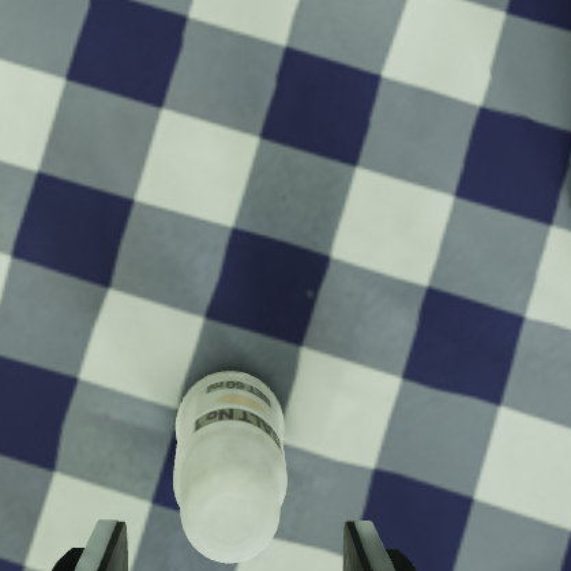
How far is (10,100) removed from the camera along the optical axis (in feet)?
0.64

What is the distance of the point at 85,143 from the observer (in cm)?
19.9

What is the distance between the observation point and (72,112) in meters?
0.20

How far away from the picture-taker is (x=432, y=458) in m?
0.23

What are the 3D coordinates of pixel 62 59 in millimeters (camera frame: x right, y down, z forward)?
(-95, -96, 194)

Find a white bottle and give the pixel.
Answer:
(233, 465)

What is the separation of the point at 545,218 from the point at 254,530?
172 mm

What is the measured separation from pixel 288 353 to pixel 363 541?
0.10 meters

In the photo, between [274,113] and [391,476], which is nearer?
[274,113]

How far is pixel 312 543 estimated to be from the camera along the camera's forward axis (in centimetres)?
22.6

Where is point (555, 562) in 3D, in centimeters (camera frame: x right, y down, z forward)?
(11.1, 11.4, 23.8)

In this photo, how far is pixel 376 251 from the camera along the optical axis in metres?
0.22

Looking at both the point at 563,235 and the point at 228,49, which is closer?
the point at 228,49

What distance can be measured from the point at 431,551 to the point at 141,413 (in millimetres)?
135

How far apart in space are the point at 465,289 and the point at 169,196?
0.13 meters

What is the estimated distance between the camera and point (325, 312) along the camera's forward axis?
217 mm

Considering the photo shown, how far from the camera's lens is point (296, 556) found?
0.23 m
